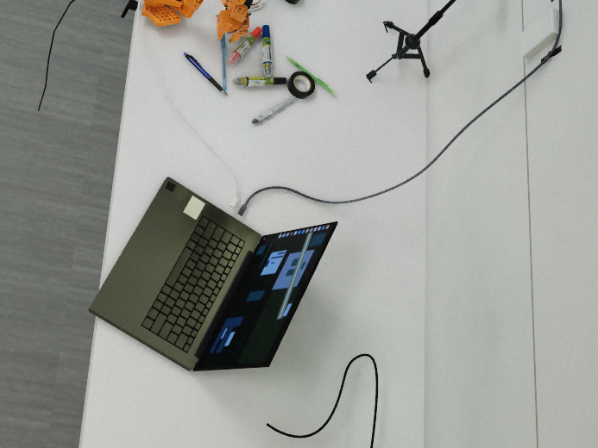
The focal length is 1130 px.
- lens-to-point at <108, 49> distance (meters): 3.29
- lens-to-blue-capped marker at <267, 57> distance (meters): 2.58
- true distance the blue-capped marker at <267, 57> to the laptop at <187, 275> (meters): 0.58
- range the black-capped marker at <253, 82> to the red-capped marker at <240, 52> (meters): 0.08
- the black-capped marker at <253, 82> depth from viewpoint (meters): 2.55
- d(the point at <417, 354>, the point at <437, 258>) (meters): 0.22
